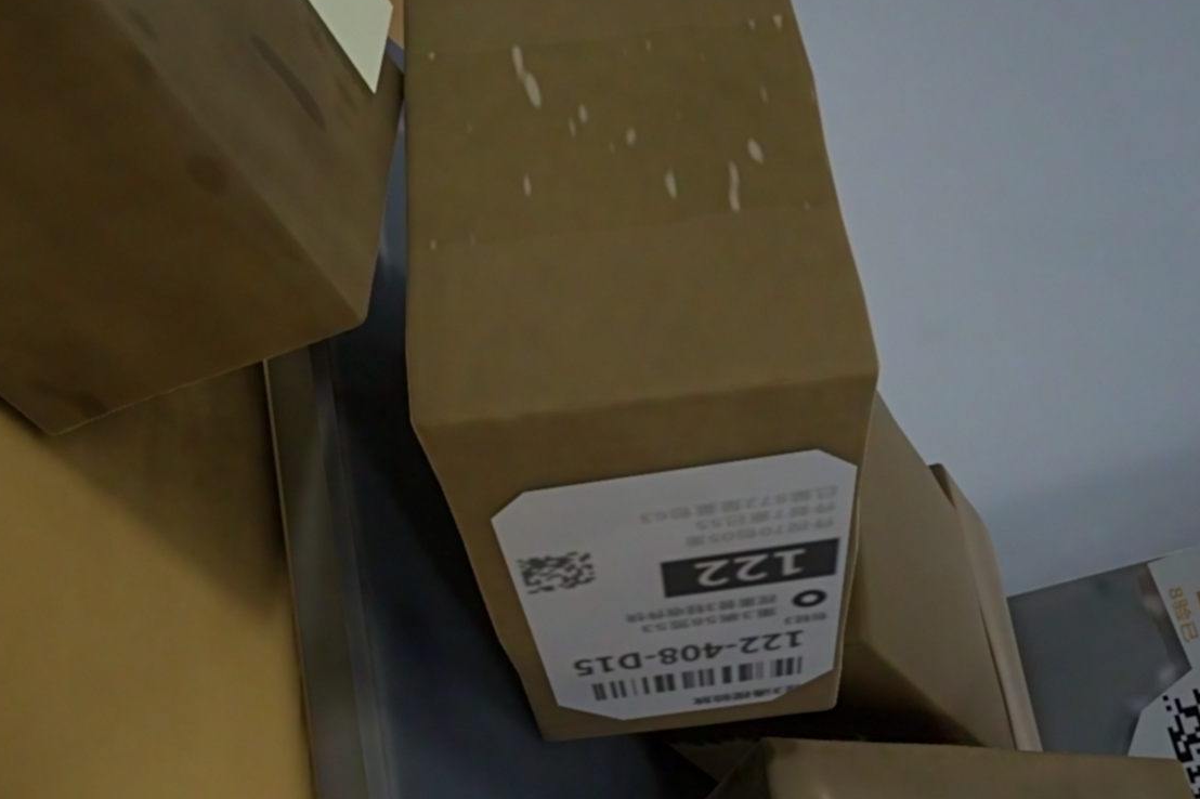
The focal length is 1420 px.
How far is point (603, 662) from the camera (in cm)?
32.3
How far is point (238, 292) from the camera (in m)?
0.232
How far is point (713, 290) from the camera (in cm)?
23.9
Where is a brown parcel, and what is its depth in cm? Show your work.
Pixel: (615, 180)
Opposite edges: (406, 349), (865, 296)
Apparent size = sqrt((865 - 406)**2 + (349 - 296)**2) = 462 px
Physical size ~ 7.7 cm
Distance = focal length * physical size / apparent size = 1420 * 7.7 / 462 = 23.7 cm
